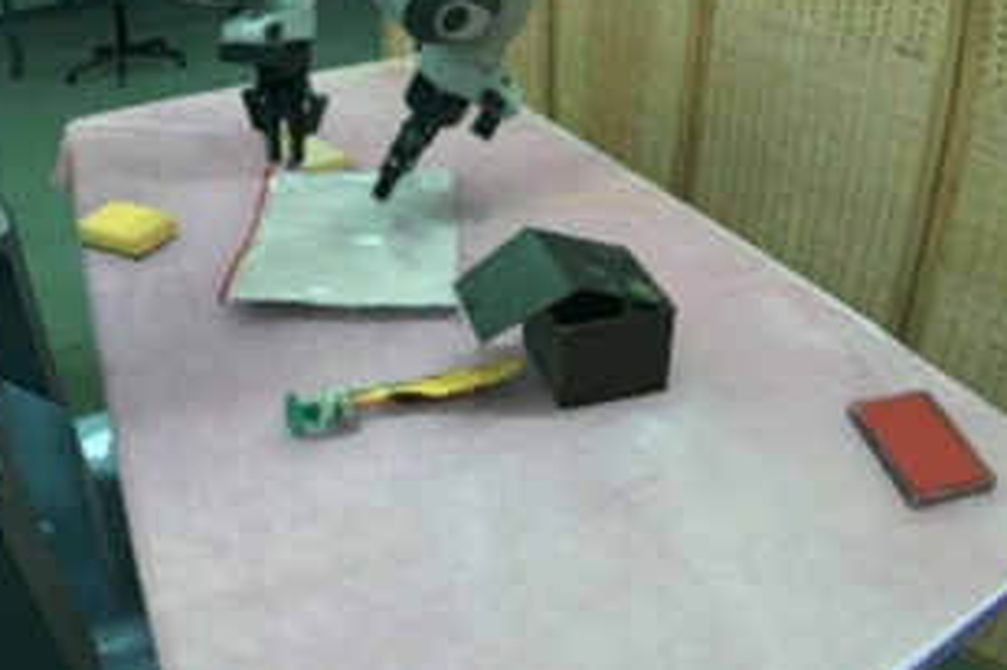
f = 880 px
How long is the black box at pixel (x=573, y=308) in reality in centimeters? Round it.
18
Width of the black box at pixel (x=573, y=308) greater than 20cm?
Nope
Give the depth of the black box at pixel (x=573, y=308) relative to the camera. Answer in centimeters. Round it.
81
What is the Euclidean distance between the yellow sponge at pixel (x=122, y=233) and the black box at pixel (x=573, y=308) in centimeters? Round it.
52
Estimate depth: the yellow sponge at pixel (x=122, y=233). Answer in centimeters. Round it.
98
